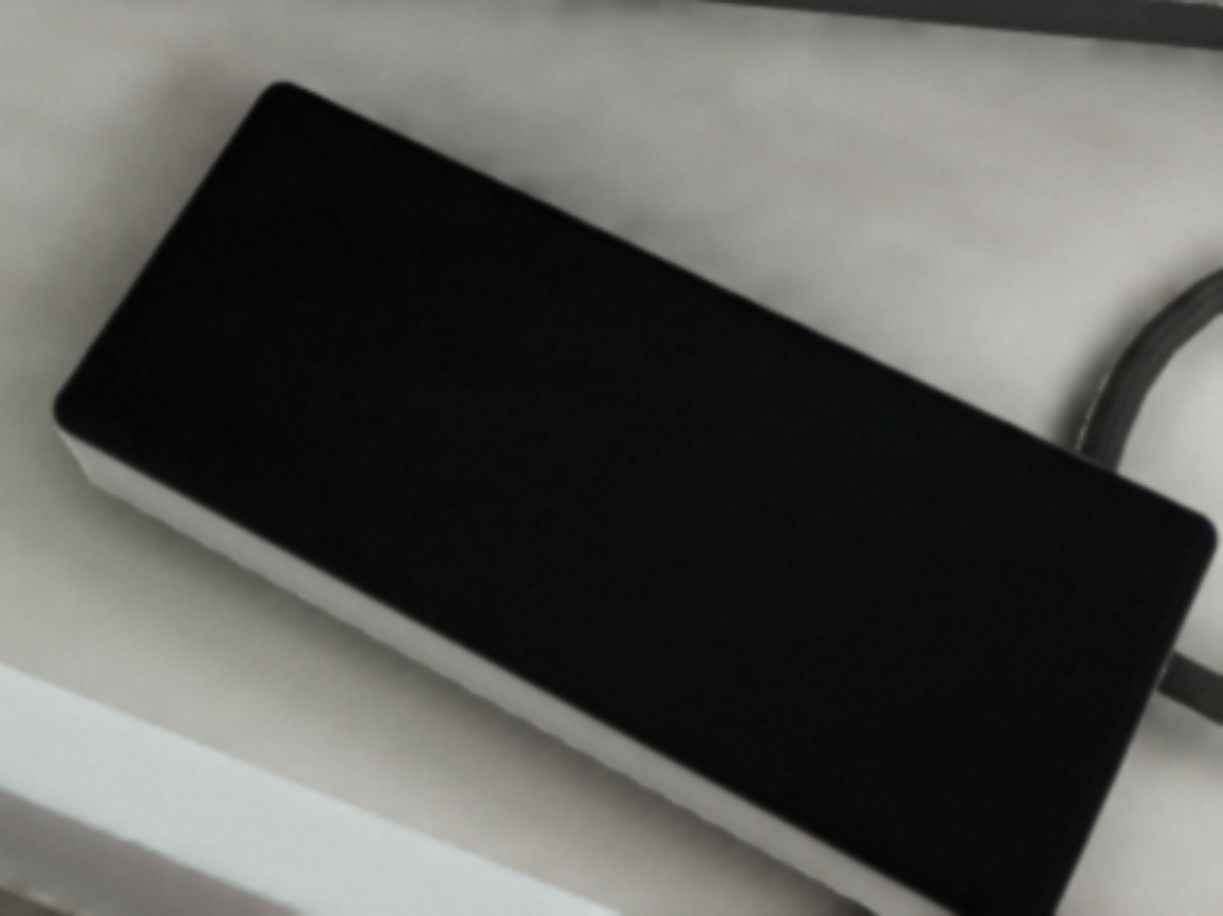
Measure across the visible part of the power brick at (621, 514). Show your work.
True size ≈ 14.8 cm
Endpoints: (130, 282), (1127, 754)
Apparent size = √((1127 − 130)² + (754 − 282)²) = 1103 px
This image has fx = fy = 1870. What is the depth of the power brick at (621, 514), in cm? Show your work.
Distance from the camera = focal length × true size ÷ apparent size = 1870 × 14.8 ÷ 1103 = 25.1 cm
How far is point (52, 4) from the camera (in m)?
0.32
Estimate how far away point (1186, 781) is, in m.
0.26
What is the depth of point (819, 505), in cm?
25.0
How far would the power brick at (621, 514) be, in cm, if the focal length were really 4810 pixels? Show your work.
Distance from the camera = focal length × true size ÷ apparent size = 4810 × 14.8 ÷ 1103 = 64.5 cm
